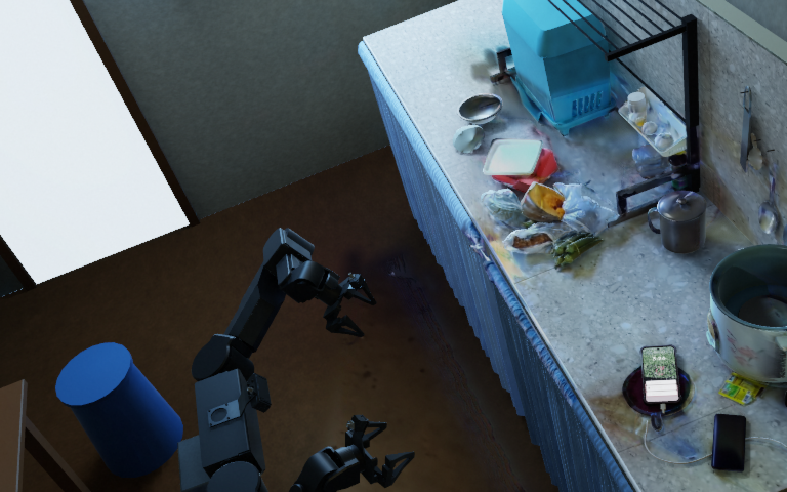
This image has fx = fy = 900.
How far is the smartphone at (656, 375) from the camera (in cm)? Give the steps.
True span ≈ 8.0 cm
Endpoints: (642, 377), (678, 374)
Span in the image = √((678 - 642)² + (377 - 374)²) = 36 px
Distance = focal length × true span / span in the image = 900 × 8.0 / 36 = 200.0 cm
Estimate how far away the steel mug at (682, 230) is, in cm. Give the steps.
True span ≈ 14.3 cm
Endpoints: (650, 229), (705, 232)
Span in the image = √((705 - 650)² + (232 - 229)²) = 55 px
Distance = focal length × true span / span in the image = 900 × 14.3 / 55 = 234.0 cm
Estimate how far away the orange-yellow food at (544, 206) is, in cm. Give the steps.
True span ≈ 12.3 cm
Endpoints: (524, 195), (563, 217)
Span in the image = √((563 - 524)² + (217 - 195)²) = 45 px
Distance = focal length × true span / span in the image = 900 × 12.3 / 45 = 246.0 cm
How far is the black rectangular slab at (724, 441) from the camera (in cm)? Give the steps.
True span ≈ 6.3 cm
Endpoints: (713, 441), (744, 443)
Span in the image = √((744 - 713)² + (443 - 441)²) = 31 px
Distance = focal length × true span / span in the image = 900 × 6.3 / 31 = 182.9 cm
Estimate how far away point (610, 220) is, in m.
2.493
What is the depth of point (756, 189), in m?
2.200
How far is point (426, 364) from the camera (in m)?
3.586
